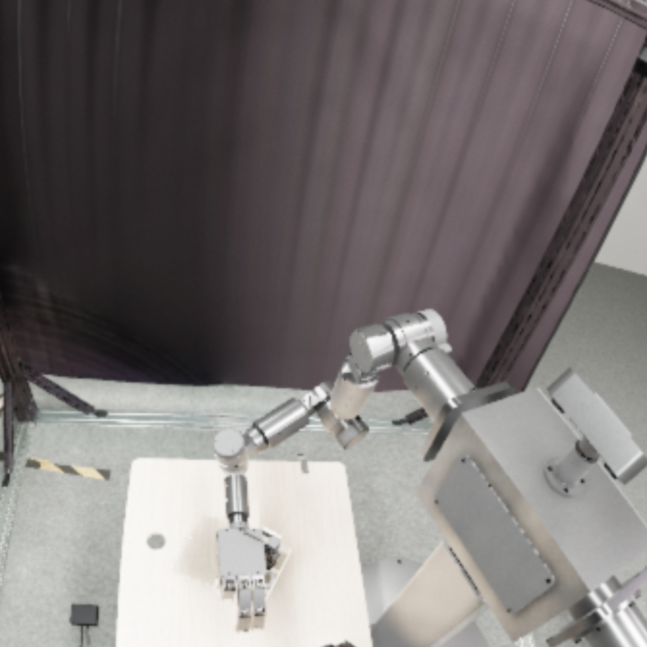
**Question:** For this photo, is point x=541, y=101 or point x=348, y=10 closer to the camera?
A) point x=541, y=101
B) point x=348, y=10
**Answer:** B

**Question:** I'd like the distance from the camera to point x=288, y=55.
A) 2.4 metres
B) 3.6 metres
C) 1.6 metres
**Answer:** C

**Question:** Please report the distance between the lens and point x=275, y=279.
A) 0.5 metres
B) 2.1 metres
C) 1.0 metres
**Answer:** B

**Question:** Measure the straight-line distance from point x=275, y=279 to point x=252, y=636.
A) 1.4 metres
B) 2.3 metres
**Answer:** A

